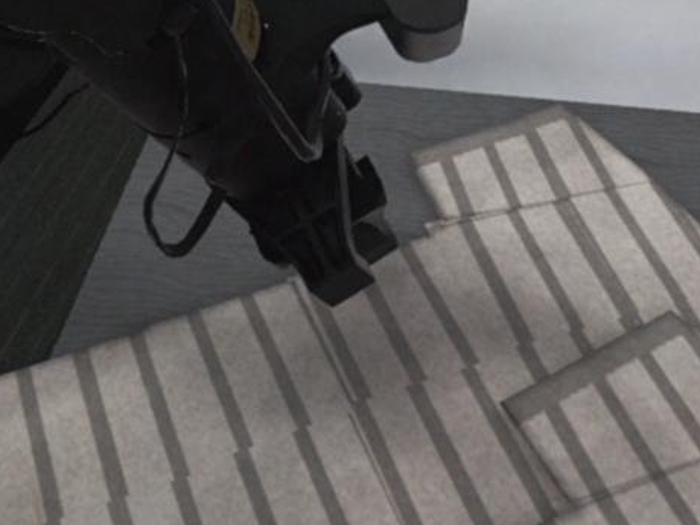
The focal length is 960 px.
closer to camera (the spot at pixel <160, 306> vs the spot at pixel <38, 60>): the spot at pixel <160, 306>
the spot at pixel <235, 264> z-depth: 19 inches
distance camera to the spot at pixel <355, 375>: 17 inches
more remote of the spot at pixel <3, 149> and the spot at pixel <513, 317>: the spot at pixel <3, 149>
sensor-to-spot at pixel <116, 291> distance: 19 inches
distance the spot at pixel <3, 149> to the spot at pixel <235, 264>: 12 inches
